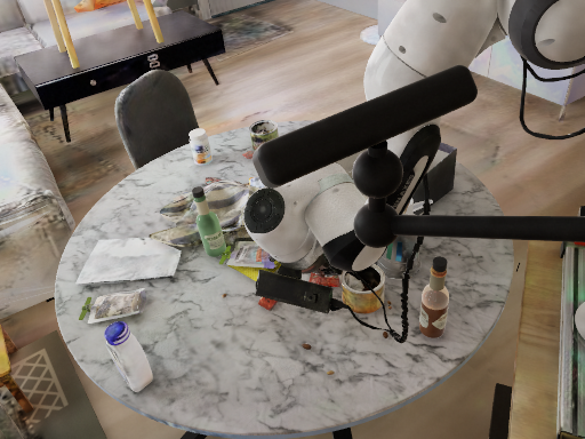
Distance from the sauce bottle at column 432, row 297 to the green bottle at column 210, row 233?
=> approximately 49.3 centimetres
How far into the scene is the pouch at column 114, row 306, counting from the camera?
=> approximately 104.4 centimetres
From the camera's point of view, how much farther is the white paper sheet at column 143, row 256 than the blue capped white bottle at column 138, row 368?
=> approximately 30.3 centimetres
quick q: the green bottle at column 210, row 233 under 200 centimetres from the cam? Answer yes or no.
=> yes
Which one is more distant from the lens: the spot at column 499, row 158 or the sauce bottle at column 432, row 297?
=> the spot at column 499, row 158
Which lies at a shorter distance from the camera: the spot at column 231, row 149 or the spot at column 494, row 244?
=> the spot at column 494, row 244
